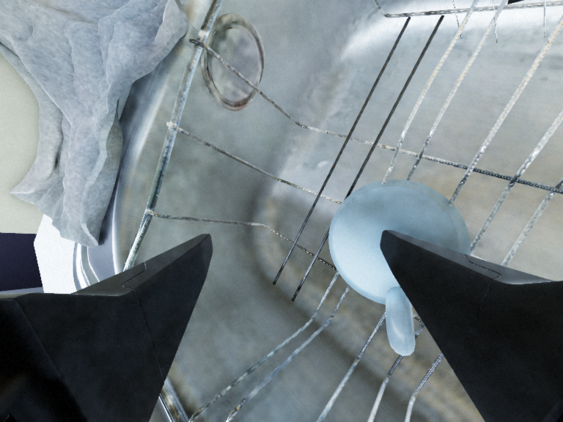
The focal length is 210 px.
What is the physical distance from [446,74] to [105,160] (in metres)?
0.32

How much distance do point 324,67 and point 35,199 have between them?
0.36 meters

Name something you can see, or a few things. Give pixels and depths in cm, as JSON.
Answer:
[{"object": "wire sink rack", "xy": [191, 64], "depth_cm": 12.5}]

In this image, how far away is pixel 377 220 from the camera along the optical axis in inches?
5.40

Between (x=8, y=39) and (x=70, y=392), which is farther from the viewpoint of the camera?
(x=8, y=39)

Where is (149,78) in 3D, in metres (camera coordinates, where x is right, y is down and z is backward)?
(-0.099, -0.100, -0.161)

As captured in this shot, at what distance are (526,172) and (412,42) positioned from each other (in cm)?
17.7

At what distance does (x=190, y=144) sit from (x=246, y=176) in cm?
8.1

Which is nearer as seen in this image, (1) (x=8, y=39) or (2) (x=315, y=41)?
(1) (x=8, y=39)

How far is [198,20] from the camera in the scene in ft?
0.50

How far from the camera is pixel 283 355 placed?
160 mm

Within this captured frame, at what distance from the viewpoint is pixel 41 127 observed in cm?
20.7

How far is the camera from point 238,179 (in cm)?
25.3

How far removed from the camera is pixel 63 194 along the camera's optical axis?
20.9 cm

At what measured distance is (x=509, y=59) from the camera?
7.67 inches

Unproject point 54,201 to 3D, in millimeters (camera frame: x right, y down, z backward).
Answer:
(-227, -10, -215)

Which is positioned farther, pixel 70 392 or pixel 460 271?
pixel 460 271

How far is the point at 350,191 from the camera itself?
0.17 meters
